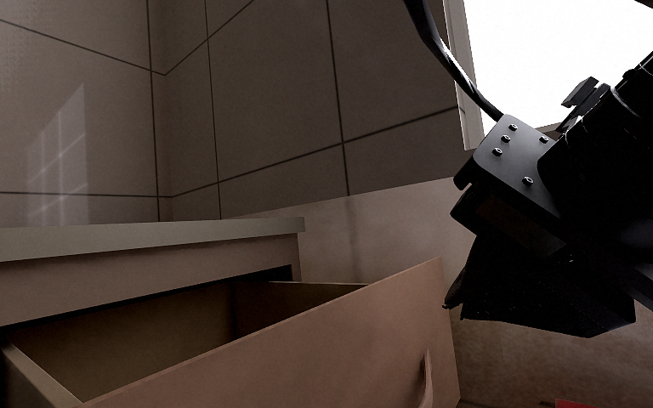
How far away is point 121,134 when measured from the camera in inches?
30.40

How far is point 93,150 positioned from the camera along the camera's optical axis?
28.34 inches

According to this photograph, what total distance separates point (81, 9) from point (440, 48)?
0.984m

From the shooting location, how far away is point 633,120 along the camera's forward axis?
0.090 m

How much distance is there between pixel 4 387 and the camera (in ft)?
0.765

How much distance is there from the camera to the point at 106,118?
0.752 meters

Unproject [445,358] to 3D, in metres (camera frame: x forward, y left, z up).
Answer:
(0.313, -0.123, -0.160)

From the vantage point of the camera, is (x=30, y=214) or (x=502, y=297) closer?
(x=502, y=297)

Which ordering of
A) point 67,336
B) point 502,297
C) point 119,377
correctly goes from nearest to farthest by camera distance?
point 502,297 < point 67,336 < point 119,377

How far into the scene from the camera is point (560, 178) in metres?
0.110

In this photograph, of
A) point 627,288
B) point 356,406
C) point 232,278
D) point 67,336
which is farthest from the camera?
point 232,278

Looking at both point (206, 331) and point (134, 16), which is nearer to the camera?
point (206, 331)

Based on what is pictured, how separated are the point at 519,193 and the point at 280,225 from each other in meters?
0.376

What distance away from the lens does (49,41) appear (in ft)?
2.241

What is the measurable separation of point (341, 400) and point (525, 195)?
5.79 inches

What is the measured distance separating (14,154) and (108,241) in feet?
1.838

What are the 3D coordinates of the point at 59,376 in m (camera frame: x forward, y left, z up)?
(0.341, 0.300, -0.195)

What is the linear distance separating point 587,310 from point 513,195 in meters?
0.051

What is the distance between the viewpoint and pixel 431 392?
222mm

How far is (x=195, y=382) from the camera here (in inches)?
4.34

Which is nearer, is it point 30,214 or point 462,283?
point 462,283

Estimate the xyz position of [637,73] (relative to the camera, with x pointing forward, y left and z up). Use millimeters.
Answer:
(94, -97, 41)

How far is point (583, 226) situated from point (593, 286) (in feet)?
0.084
